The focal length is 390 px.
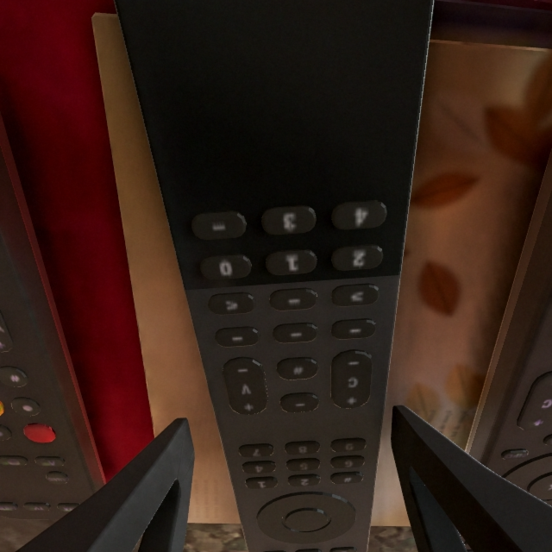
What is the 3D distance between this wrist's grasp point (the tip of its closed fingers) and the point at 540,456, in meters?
0.069

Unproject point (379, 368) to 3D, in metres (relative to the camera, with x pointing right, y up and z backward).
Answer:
(0.024, -0.021, -0.088)

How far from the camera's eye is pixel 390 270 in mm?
74

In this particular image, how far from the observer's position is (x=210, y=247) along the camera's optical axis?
0.071 meters

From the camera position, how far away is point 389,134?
60 millimetres

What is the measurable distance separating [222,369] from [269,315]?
18 mm

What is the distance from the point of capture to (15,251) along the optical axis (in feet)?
0.274

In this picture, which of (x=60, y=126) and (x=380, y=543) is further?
(x=380, y=543)

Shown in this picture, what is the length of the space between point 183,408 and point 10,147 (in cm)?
8.0

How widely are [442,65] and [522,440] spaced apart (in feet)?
0.310

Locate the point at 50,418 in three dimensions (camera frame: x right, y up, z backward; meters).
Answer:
(-0.064, -0.041, -0.111)

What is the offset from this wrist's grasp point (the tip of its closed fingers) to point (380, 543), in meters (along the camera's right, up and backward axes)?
(0.047, -0.088, -0.083)

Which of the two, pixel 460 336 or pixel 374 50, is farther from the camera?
pixel 460 336

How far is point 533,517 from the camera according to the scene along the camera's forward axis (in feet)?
0.184

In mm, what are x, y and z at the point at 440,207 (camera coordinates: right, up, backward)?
(36, 15, -84)

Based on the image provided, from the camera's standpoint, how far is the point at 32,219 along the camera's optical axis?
0.315 ft

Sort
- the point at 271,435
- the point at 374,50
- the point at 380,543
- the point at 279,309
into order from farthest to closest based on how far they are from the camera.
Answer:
the point at 380,543 > the point at 271,435 > the point at 279,309 > the point at 374,50

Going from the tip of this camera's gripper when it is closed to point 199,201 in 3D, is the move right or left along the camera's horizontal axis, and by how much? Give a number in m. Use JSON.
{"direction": "left", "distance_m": 0.017}

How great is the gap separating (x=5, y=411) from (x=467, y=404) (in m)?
0.134

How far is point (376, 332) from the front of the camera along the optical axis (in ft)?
0.270

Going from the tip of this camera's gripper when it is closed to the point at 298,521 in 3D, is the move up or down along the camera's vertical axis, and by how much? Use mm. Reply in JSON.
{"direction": "down", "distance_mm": 36}

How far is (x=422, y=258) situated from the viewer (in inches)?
3.58

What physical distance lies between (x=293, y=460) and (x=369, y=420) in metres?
0.025

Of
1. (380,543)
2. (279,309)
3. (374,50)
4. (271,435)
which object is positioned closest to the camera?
(374,50)

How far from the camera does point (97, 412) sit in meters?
0.133

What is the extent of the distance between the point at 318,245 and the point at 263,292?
0.048ft
